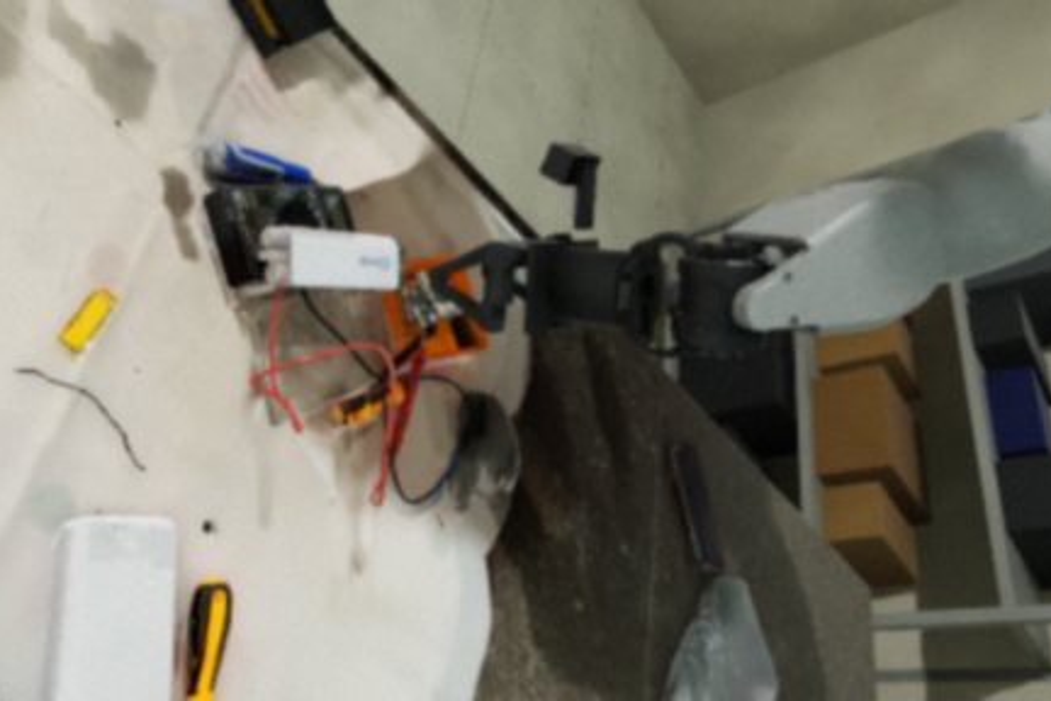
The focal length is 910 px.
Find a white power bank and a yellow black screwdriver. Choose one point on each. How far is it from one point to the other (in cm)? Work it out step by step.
White power bank: pixel (130, 599), depth ≈ 48.4 cm
Yellow black screwdriver: pixel (215, 631), depth ≈ 51.4 cm
Offset across the image ≈ 4.6 cm
Depth offset = 51.4 - 48.4 = 3.0 cm
Total distance = sqrt(offset across the image^2 + depth offset^2) = sqrt(4.6^2 + 3.0^2) = 5.5 cm
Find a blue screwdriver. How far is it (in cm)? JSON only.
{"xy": [259, 161], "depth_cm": 62.9}
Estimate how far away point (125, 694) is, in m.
0.470
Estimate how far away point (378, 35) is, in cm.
209.6
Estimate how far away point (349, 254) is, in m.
0.636
